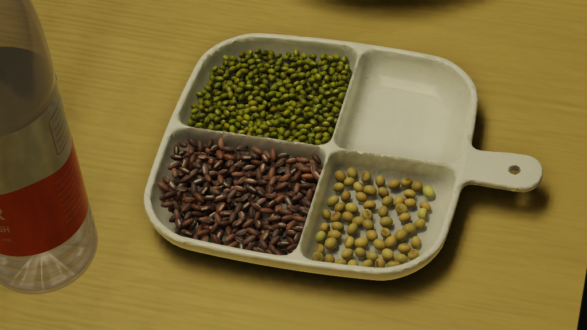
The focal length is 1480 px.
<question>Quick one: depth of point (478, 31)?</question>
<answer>around 88.8 cm</answer>
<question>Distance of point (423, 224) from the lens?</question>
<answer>around 78.2 cm</answer>
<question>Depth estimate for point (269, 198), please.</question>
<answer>around 79.8 cm</answer>
